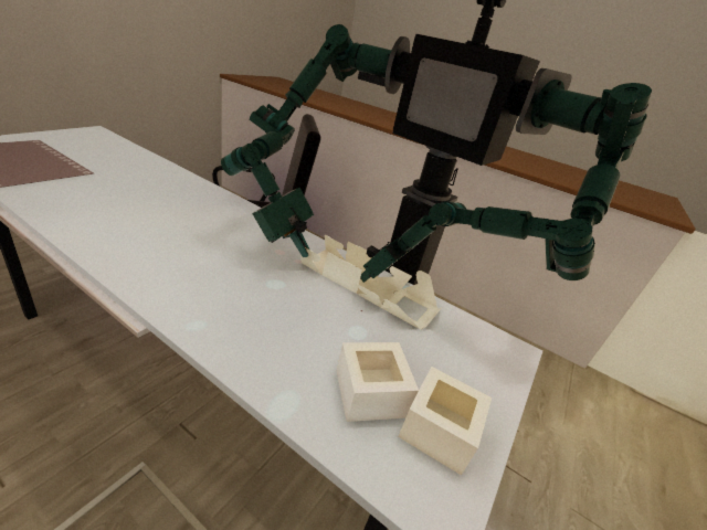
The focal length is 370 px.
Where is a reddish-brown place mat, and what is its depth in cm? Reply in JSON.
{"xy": [54, 166], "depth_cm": 133.6}
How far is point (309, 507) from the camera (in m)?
1.30
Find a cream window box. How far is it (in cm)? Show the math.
Location: (440, 404)
Opposite edges: (429, 455), (466, 384)
Span in the image = √((466 - 429)² + (455 - 384)²) = 80 px
True span ≈ 14.6 cm
Distance = focal length × true span / span in the image = 370 × 14.6 / 80 = 67.5 cm
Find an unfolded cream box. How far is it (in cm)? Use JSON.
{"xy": [414, 307], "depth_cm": 101.5}
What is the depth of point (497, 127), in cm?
101.5
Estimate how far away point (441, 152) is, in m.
1.14
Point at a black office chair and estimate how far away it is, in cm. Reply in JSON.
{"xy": [299, 159], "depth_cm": 186.4}
